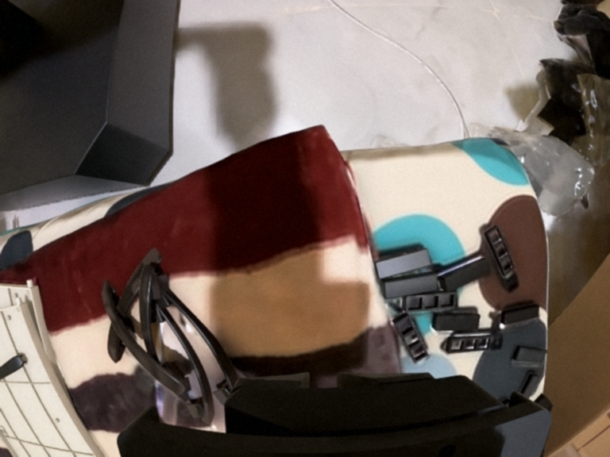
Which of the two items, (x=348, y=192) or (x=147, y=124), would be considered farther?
(x=147, y=124)

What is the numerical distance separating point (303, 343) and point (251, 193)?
0.358 ft

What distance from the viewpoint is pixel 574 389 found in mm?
245

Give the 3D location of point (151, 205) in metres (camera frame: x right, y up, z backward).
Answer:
(-0.124, 0.019, -0.222)

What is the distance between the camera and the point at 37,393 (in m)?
0.211

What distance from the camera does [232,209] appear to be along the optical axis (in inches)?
7.79

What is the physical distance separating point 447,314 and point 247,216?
0.569 feet

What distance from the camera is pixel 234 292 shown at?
19.6 cm

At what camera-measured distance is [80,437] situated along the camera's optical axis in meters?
0.217

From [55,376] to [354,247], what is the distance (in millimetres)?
322

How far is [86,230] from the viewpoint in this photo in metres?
0.225

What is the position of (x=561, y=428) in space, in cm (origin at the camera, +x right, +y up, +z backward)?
(32.8, -25.5, -22.6)

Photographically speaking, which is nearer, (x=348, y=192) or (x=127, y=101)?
(x=348, y=192)

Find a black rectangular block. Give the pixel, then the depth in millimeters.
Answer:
(388, 270), 219 millimeters

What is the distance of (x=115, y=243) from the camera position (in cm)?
21.8

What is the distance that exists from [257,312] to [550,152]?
624 mm

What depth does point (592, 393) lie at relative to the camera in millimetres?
217

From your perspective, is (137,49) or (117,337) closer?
(117,337)
